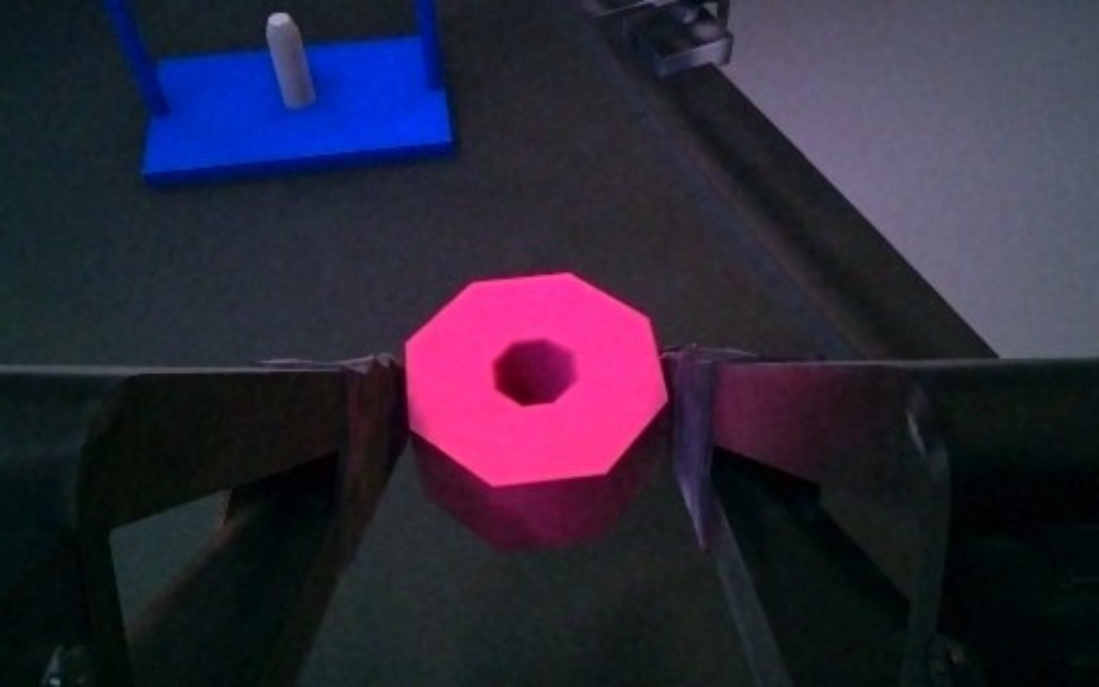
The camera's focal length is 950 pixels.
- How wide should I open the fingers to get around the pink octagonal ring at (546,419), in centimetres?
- 3.4 centimetres
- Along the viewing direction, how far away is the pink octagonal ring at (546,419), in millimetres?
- 122 millimetres
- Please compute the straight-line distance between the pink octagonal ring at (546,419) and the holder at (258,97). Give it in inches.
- 6.5 inches
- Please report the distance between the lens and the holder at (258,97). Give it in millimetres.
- 249 millimetres
